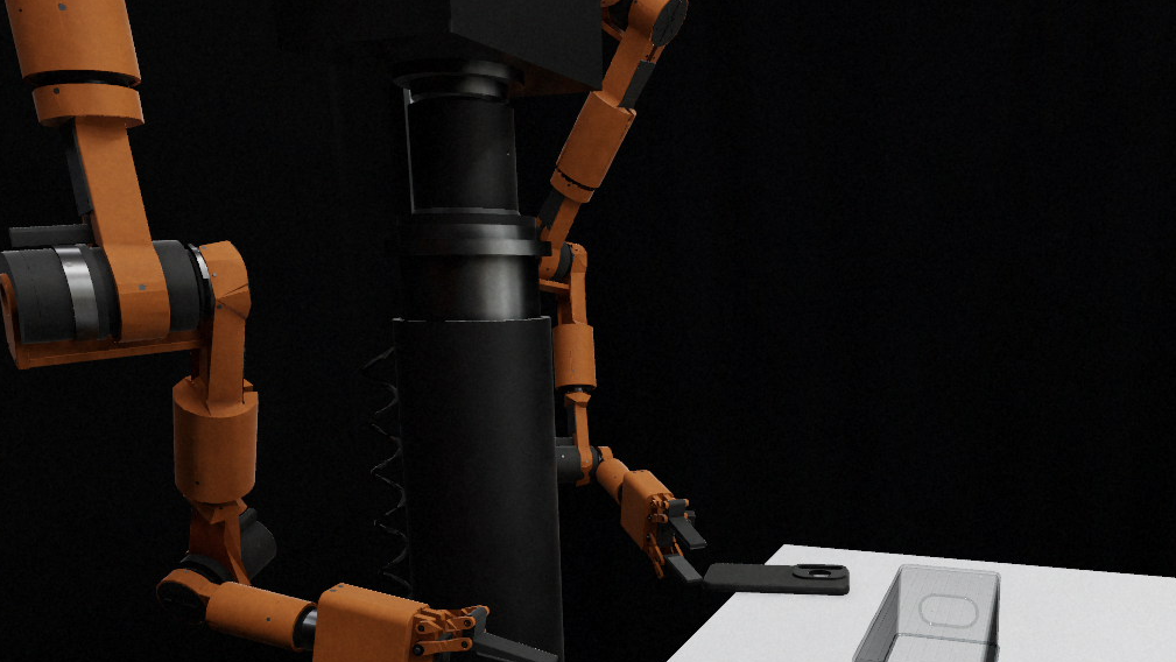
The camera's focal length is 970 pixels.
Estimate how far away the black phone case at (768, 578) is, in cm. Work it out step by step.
Physical size ≈ 16.6 cm
Opposite edges: (703, 578), (849, 580)
Apparent size = √((849 - 703)² + (580 - 578)²) = 146 px
Distance = focal length × physical size / apparent size = 970 × 16.6 / 146 = 110.3 cm
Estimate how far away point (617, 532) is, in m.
2.23
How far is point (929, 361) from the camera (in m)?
2.02
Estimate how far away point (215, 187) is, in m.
1.61
